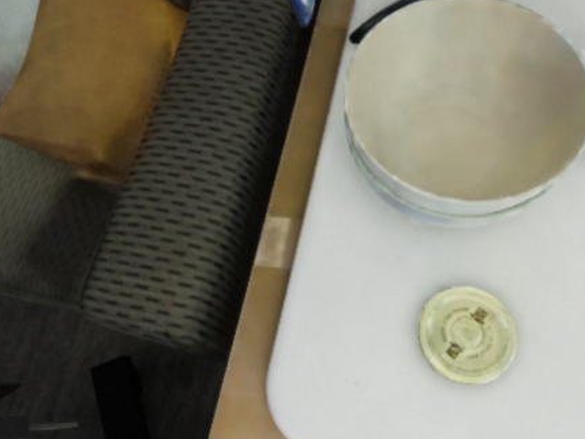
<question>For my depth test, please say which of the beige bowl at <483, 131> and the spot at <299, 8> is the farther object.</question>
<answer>beige bowl at <483, 131></answer>
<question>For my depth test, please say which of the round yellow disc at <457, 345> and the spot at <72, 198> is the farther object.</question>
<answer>spot at <72, 198></answer>
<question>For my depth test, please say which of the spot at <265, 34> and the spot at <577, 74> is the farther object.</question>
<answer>spot at <265, 34></answer>
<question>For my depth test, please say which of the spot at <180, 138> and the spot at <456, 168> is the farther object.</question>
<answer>spot at <180, 138></answer>
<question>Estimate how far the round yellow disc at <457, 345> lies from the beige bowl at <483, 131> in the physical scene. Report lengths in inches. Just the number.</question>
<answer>6</answer>
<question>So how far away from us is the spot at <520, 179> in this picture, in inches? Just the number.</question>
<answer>13</answer>
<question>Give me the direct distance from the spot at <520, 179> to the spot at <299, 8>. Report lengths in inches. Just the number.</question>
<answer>7</answer>
